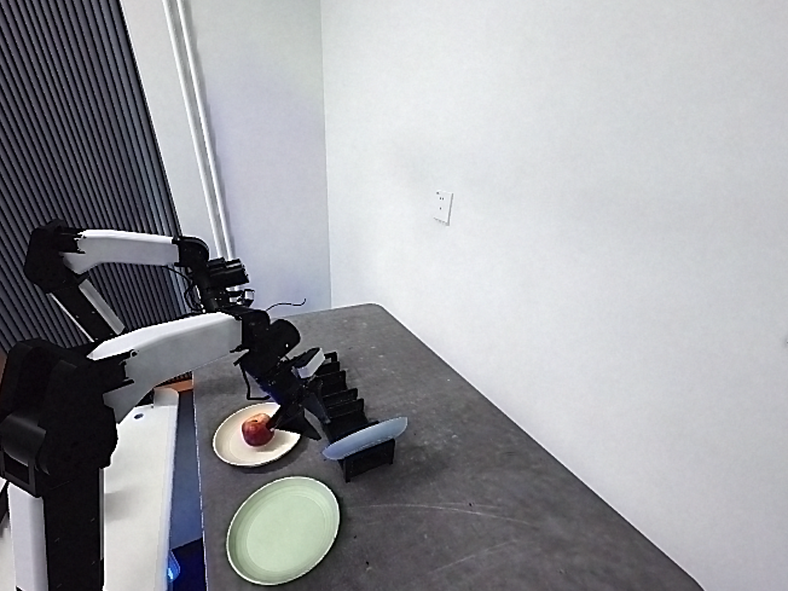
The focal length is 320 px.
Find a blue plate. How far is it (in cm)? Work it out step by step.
Location: (352, 447)
Endpoints: (324, 455), (407, 422)
Size in the image = √((407 - 324)² + (455 - 422)²) = 89 px
True size ≈ 18.2 cm
Distance = focal length · true size / size in the image = 320 · 18.2 / 89 = 65.4 cm
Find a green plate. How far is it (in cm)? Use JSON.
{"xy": [280, 545], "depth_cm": 58.4}
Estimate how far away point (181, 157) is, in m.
1.435
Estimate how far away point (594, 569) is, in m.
0.598
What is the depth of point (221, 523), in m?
0.612
